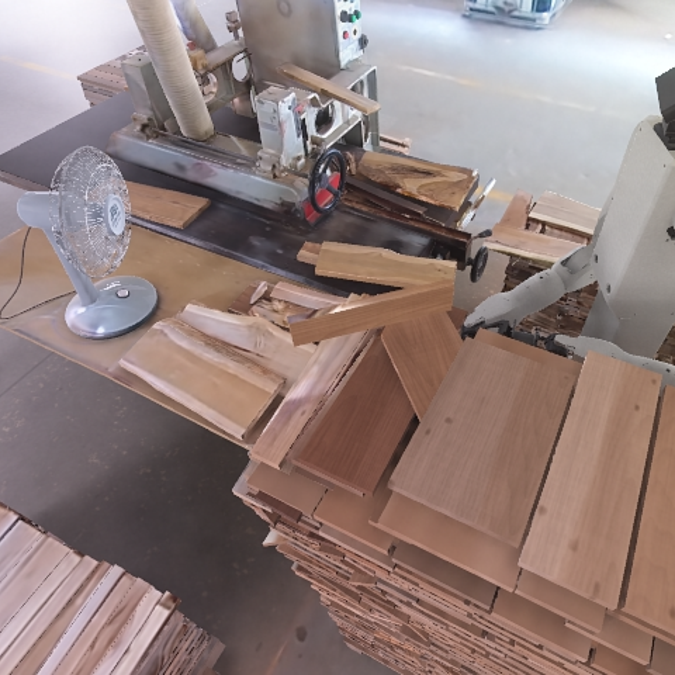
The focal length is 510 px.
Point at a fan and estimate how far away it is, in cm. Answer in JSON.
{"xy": [99, 220], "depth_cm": 139.0}
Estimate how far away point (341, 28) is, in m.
2.042
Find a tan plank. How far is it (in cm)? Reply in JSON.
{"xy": [186, 362], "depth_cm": 146.6}
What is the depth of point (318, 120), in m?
2.346
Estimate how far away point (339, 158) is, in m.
1.802
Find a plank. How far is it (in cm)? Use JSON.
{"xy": [432, 269], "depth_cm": 173.1}
